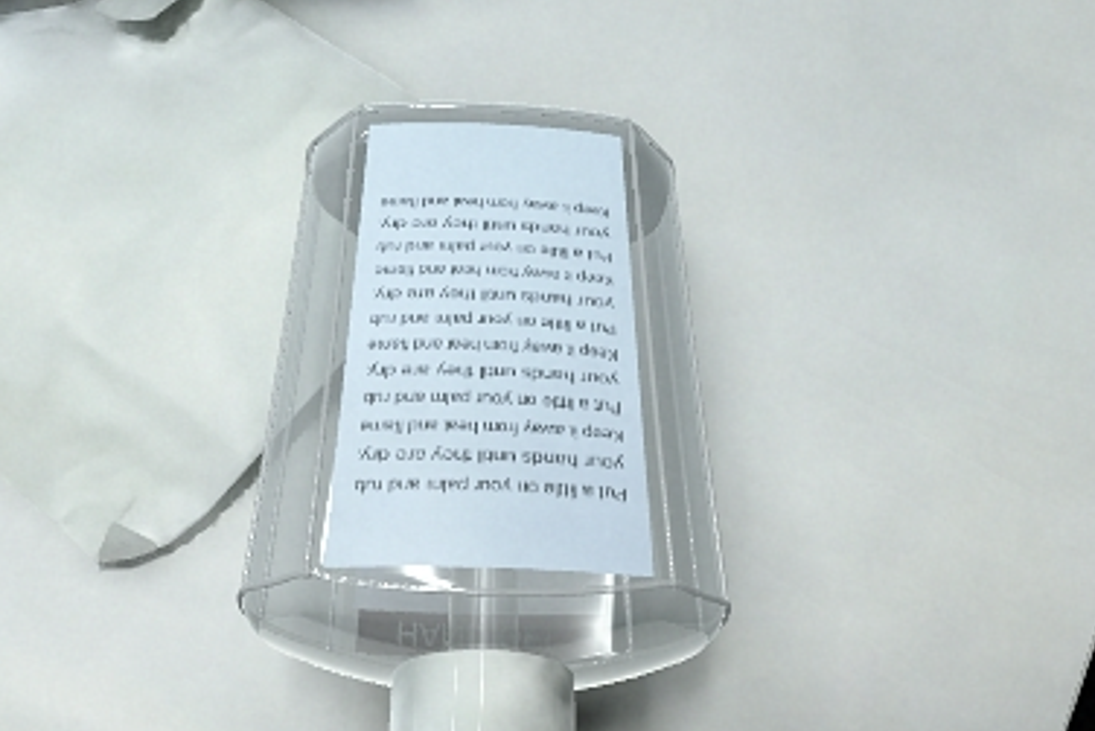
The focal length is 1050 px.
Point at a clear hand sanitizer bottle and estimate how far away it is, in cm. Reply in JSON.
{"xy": [563, 426], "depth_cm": 16.1}
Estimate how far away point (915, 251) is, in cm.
22.9
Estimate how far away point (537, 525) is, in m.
0.151
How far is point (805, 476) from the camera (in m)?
0.205
